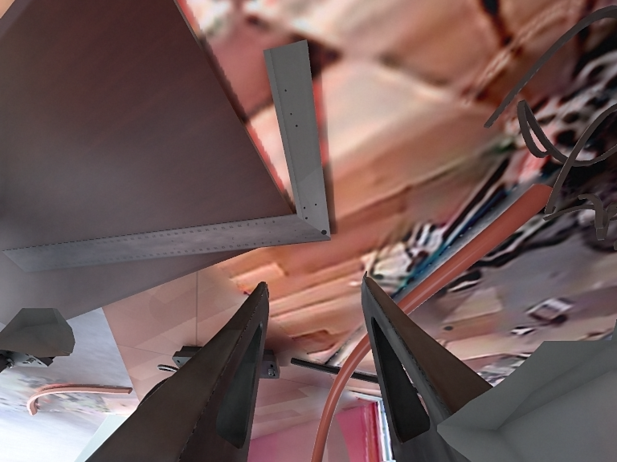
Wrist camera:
- does point column 98, row 214 exceed 10 cm in distance from the camera
Return JSON.
- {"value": true}
- Quick one: depth of point column 180, row 143 in cm? Round it. Return JSON.
- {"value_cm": 17}
- Depth order question: does point column 361, row 346 come after point column 103, row 228 going away from the camera? Return JSON.
- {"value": true}
- Point column 558, row 399 and point column 2, row 50: which one is nearer to the camera? Return JSON.
- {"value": "point column 558, row 399"}
- What distance separates point column 115, row 16 from the camera in cm? Round it. Return JSON.
- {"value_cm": 13}
- Using depth, how far is point column 115, row 16 from point column 361, row 346 in cm? Round it. Return JSON.
- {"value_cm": 43}
